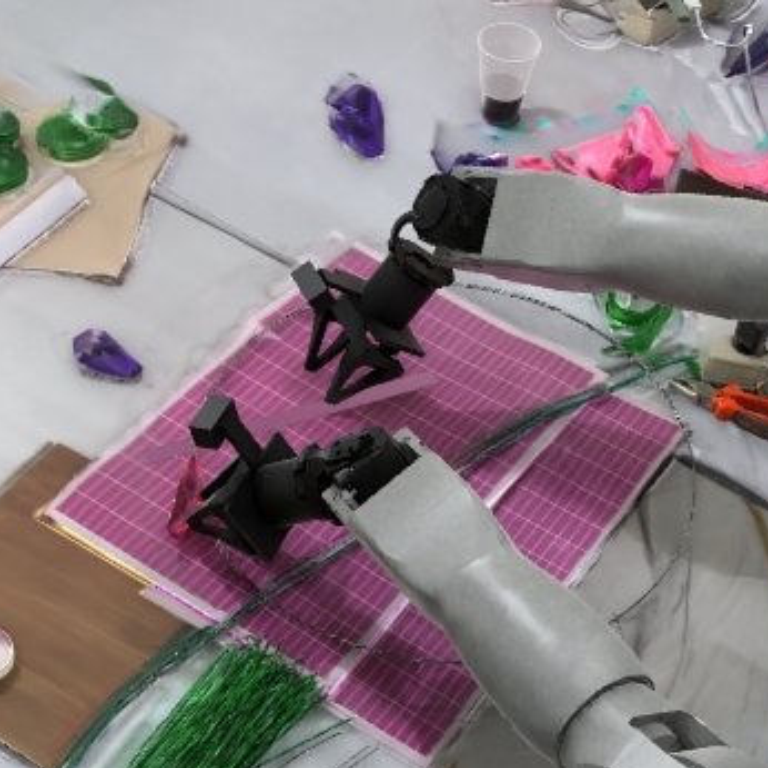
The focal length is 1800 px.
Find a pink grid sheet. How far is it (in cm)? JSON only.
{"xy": [549, 533], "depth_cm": 171.5}
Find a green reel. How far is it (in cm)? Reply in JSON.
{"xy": [87, 143], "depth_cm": 199.2}
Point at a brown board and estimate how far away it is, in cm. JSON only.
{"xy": [85, 600], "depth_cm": 161.7}
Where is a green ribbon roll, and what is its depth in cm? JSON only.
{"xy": [1, 176], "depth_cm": 194.5}
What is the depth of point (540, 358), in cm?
184.3
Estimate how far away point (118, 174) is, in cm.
198.3
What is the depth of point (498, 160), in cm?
201.5
